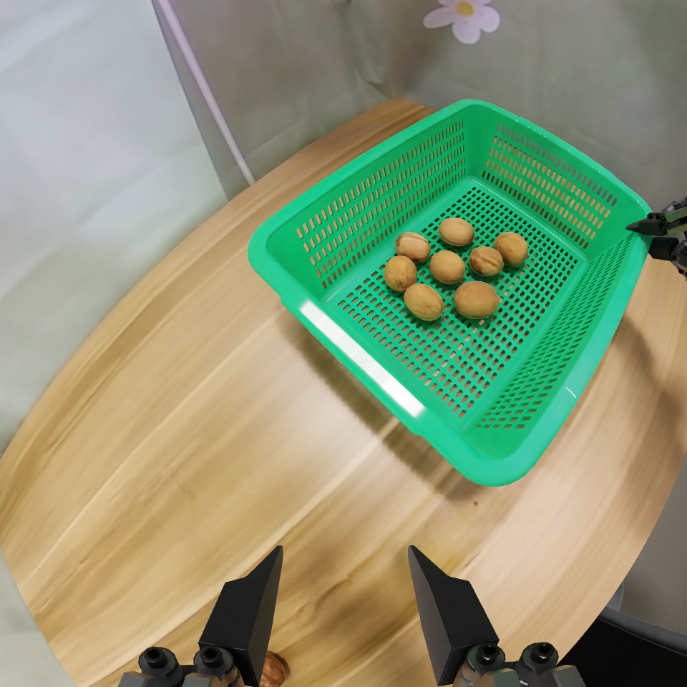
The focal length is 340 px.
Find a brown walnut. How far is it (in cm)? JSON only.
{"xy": [421, 301], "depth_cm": 29.4}
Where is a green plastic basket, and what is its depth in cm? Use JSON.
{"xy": [599, 303], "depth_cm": 21.5}
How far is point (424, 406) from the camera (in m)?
0.188
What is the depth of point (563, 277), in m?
0.318
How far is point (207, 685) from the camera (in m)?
0.037
